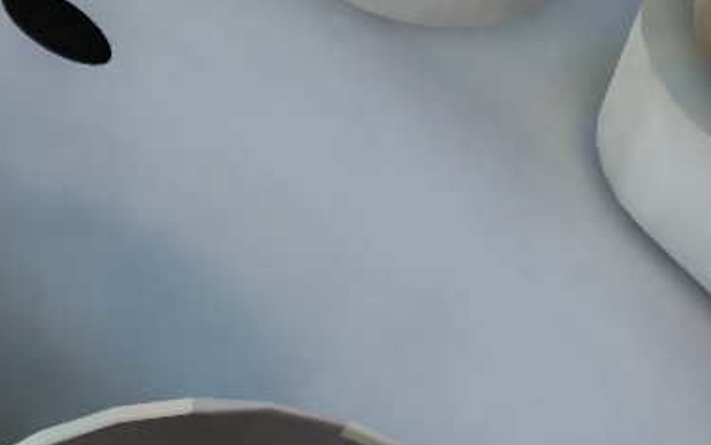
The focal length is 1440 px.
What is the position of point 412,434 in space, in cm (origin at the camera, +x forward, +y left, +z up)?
(26.9, -1.0, -3.9)

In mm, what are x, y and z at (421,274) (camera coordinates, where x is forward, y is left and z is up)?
(262, -12, -9)

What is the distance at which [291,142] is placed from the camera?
0.269 m

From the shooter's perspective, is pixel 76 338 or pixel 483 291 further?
pixel 76 338

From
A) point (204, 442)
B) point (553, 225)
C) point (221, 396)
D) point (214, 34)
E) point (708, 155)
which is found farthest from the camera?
point (221, 396)

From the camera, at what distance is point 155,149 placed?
11.24 inches

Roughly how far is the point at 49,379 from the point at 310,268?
0.073 meters

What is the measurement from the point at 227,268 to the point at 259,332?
0.56 inches

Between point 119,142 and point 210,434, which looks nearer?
point 210,434

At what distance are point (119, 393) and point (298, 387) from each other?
4.5cm

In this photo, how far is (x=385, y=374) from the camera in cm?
27.1

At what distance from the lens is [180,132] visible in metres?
0.281

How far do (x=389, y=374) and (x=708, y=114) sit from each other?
8.1cm

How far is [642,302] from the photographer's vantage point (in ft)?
0.788

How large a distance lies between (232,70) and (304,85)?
1.5cm

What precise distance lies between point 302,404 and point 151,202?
5.1 cm

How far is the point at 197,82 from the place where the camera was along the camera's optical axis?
27.5 cm

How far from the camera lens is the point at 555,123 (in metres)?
0.253

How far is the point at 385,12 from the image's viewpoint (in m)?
0.259

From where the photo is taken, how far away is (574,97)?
0.844 ft

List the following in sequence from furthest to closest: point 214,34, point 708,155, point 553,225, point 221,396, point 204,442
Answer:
point 221,396 > point 214,34 > point 553,225 > point 708,155 > point 204,442

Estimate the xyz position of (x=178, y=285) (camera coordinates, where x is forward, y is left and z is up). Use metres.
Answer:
(0.293, 0.036, -0.013)

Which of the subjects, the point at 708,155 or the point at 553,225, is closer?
the point at 708,155
